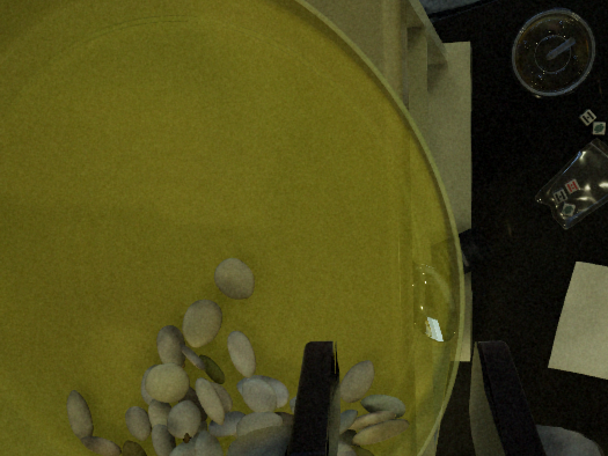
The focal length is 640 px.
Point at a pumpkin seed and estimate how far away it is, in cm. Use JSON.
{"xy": [241, 346], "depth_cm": 20.3}
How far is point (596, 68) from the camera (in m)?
0.837
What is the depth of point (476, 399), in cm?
13.8
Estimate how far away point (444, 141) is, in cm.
81.1
